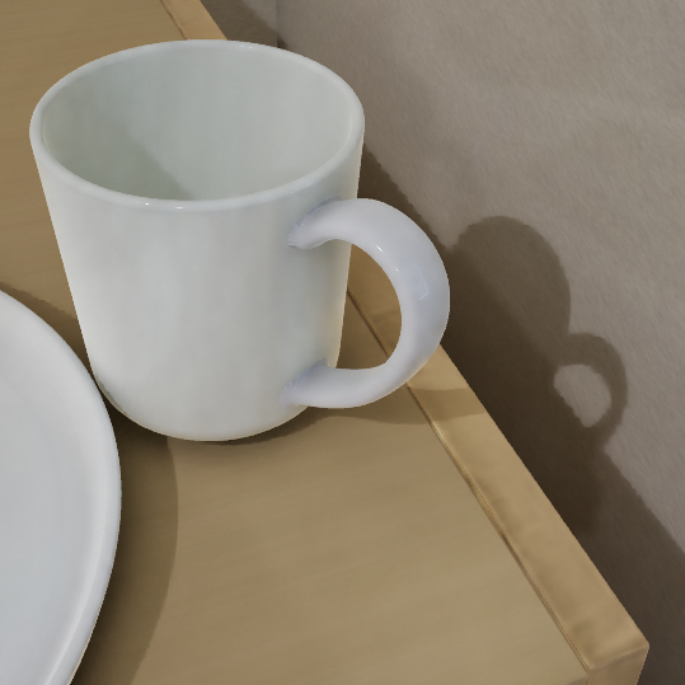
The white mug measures 0.086 meters across.
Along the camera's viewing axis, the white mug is 0.288 meters out.
